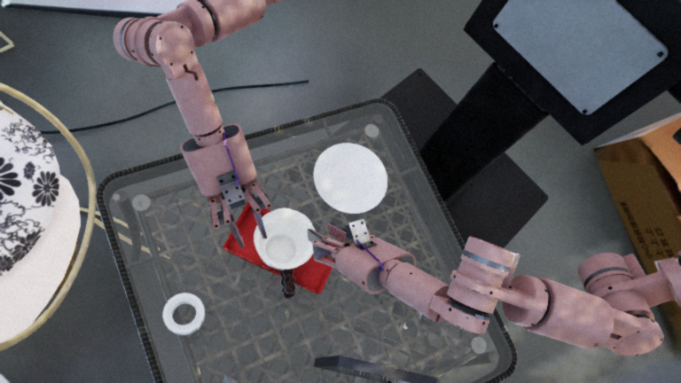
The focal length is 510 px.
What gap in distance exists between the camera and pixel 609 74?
0.756 meters

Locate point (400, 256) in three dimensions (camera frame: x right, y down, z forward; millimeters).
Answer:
(84, 91, 721)

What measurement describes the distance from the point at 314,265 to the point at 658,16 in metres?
0.664

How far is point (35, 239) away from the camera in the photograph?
1.076 metres

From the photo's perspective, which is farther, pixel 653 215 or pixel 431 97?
pixel 653 215

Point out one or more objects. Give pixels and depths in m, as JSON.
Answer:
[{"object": "gold wire chair", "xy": [58, 300], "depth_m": 1.047}, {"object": "white plate", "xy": [335, 174], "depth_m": 1.049}, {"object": "white tape roll", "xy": [184, 298], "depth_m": 0.880}]

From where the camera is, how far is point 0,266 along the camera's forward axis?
3.424ft

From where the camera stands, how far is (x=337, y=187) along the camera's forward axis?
103.9cm

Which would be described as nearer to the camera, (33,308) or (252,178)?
(252,178)

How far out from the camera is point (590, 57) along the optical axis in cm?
76.2

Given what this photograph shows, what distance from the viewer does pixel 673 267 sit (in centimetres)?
67.2

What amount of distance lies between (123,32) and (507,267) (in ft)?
1.821

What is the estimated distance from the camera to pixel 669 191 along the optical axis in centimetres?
179.8

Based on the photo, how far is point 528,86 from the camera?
0.883 meters

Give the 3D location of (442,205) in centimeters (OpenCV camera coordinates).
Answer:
(21.3, 2.9, 107.9)

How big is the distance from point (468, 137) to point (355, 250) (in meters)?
0.480

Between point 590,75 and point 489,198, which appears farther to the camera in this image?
point 489,198

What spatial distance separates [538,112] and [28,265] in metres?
1.058
